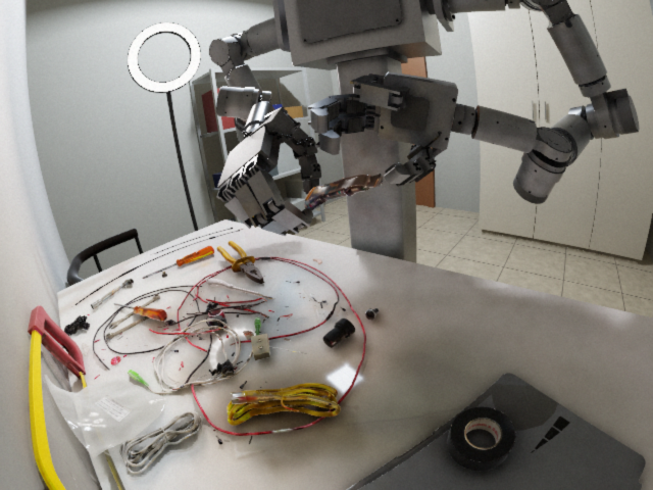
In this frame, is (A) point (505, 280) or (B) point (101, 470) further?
(A) point (505, 280)

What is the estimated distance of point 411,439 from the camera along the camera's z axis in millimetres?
277

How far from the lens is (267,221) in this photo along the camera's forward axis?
16.63 inches

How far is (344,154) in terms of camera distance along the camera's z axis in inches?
27.40

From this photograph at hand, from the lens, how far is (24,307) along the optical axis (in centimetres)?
32.4

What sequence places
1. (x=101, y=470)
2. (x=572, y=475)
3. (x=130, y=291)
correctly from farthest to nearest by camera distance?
(x=130, y=291) → (x=101, y=470) → (x=572, y=475)

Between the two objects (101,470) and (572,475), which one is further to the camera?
(101,470)

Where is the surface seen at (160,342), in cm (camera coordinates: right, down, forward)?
(-28.8, 16.9, 47.6)

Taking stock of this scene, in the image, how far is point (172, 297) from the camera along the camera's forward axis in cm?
62.1

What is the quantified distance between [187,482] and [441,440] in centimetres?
26.7

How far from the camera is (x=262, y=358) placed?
426 millimetres

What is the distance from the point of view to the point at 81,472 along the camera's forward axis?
20.4 centimetres

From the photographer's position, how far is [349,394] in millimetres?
350

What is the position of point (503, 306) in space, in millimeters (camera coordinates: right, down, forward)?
(292, 102, 455)

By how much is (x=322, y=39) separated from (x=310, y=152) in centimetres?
33.0

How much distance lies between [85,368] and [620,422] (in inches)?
31.00

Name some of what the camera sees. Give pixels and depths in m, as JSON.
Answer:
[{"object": "cream socket block", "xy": [261, 352], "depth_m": 0.421}, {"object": "translucent plastic bag", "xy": [96, 420], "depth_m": 0.279}, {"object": "utility knife", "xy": [335, 192], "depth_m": 0.401}, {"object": "black tape roll", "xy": [485, 415], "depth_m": 0.252}]

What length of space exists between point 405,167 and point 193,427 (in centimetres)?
40.4
